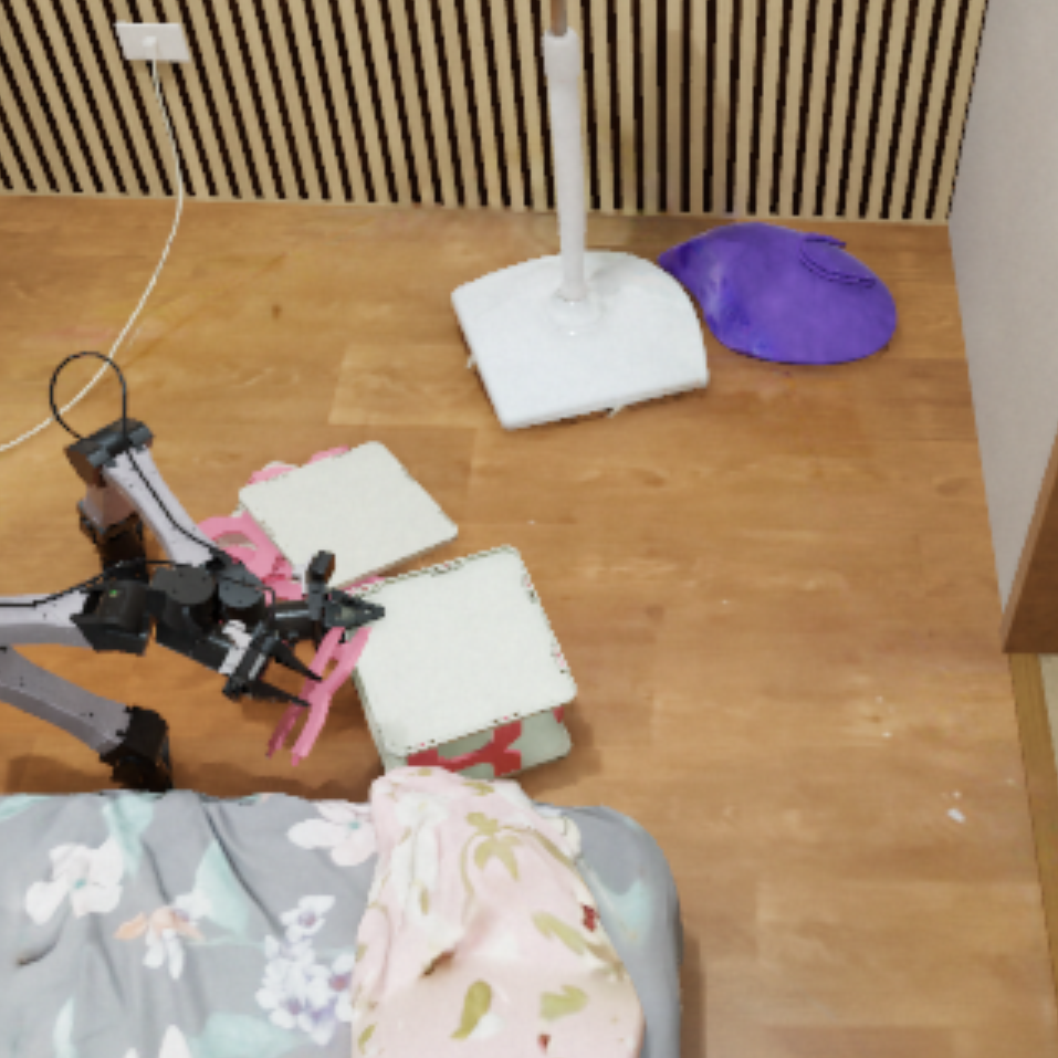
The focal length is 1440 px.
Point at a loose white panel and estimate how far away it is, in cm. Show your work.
Position in the image: (346, 489)
Opposite edges: (275, 545), (421, 485)
Span in pixels = sqrt((421 - 275)**2 + (545 - 485)**2) = 158 px
True span ~ 26.9 cm
Distance = focal length * true span / span in pixels = 1440 * 26.9 / 158 = 245.2 cm
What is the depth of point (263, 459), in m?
2.506
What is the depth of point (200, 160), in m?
2.873
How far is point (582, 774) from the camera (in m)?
2.135
